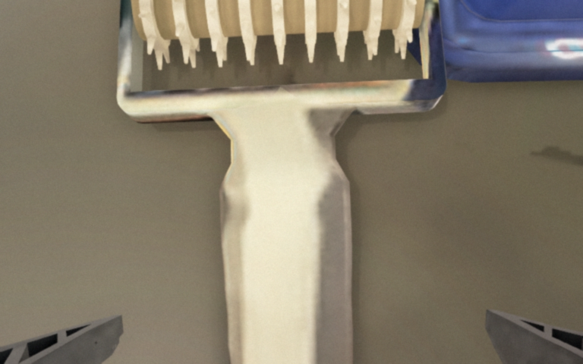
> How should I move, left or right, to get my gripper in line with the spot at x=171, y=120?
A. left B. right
A.
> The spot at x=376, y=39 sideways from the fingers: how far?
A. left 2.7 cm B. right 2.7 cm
B.
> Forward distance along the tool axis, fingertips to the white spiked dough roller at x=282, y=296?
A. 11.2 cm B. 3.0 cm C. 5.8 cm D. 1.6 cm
C.
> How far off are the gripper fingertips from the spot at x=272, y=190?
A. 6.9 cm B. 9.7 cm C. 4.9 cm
A.
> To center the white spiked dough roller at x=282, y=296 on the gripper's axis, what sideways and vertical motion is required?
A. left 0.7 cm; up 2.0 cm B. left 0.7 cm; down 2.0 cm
B.
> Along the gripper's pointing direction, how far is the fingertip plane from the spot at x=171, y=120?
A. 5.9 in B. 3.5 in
B.
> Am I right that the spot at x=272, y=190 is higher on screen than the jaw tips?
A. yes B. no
A.
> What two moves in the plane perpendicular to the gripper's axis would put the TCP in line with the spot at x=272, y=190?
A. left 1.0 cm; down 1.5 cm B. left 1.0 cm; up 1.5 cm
B.
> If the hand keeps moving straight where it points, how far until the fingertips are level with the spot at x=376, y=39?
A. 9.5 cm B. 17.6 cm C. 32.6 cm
A.
